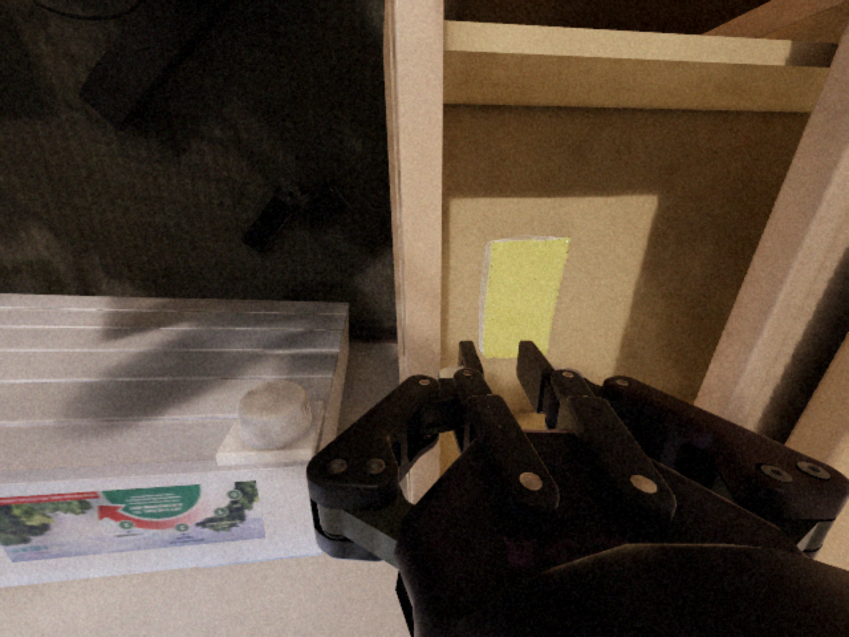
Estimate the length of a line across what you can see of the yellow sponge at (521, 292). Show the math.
Actual size ≈ 12.0 cm
Edges: (514, 356), (529, 235)
Apparent size = sqrt((529 - 514)^2 + (356 - 235)^2) = 122 px
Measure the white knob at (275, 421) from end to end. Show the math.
Actual size ≈ 6.4 cm
Edges: (275, 381), (275, 447)
Apparent size = 447 - 381 = 66 px
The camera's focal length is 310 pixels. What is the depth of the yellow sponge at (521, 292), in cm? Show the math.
Depth = focal length * actual size / apparent size = 310 * 12.0 / 122 = 30.5 cm
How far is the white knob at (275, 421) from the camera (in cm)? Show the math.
Depth = focal length * actual size / apparent size = 310 * 6.4 / 66 = 30.1 cm
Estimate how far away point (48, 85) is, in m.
0.60
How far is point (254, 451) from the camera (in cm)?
26.9
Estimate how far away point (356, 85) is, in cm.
67.7
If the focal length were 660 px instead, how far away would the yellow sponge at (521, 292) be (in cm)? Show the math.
Depth = focal length * actual size / apparent size = 660 * 12.0 / 122 = 64.9 cm
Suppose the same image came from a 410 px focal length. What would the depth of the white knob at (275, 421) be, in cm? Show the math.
Depth = focal length * actual size / apparent size = 410 * 6.4 / 66 = 39.8 cm
